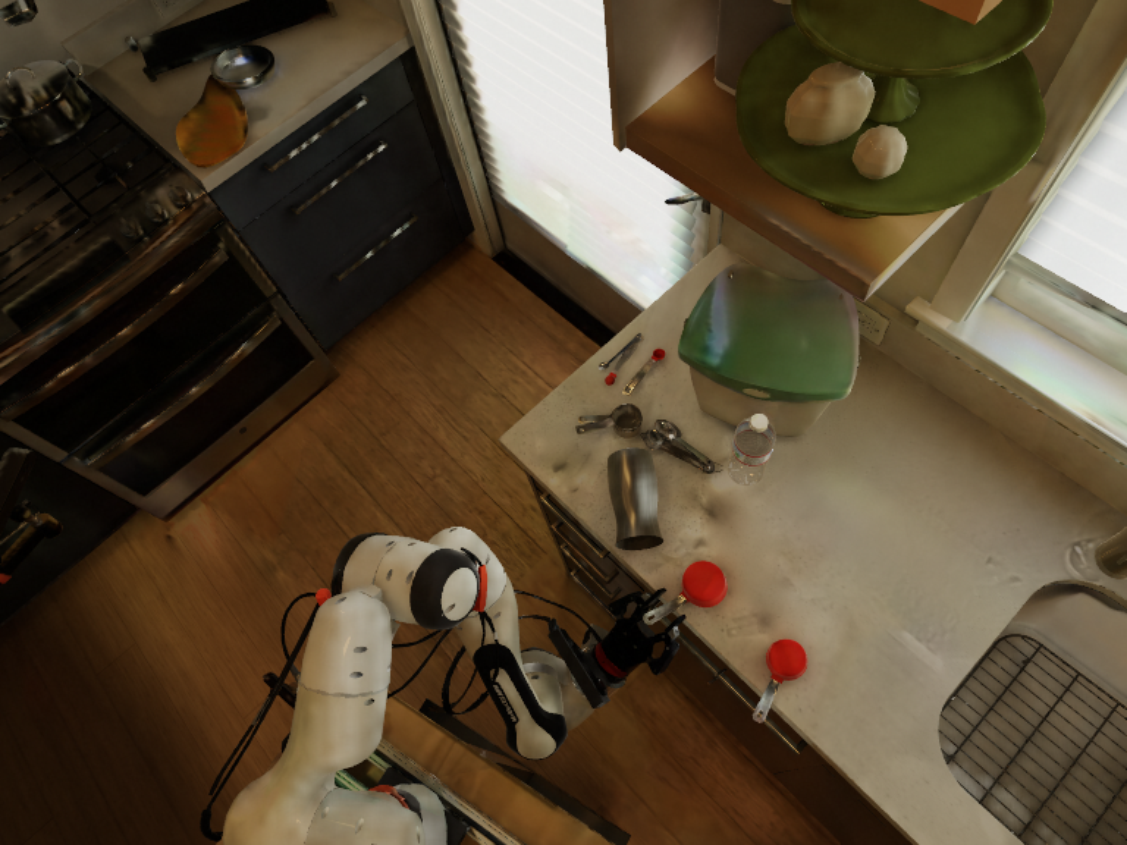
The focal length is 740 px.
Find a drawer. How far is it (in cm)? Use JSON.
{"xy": [360, 118], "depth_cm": 207.1}
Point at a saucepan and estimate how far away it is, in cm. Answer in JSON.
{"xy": [34, 100], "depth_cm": 181.0}
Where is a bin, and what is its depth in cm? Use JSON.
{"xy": [738, 357], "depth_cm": 116.4}
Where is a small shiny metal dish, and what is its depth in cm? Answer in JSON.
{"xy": [254, 68], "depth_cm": 198.6}
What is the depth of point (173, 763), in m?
2.085
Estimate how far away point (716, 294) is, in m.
1.212
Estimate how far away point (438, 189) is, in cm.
246.0
